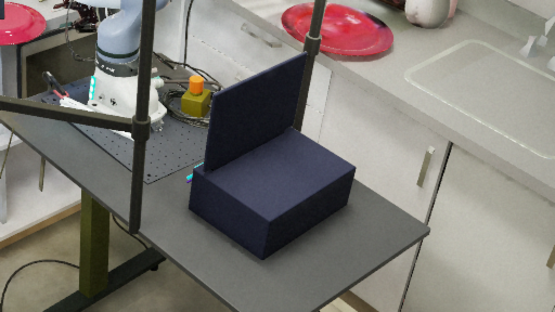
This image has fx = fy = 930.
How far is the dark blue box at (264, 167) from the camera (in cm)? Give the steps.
Real span ~ 40.7 cm
Edge pixels: (227, 86), (297, 237)
Span in the image = sqrt((297 - 227)**2 + (237 - 86)**2) = 166 px
Depth = focal length * real span / span in the image = 930 * 40.7 / 166 = 228.0 cm
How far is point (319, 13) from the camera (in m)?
2.305
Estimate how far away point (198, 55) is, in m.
3.324
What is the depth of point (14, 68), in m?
2.907
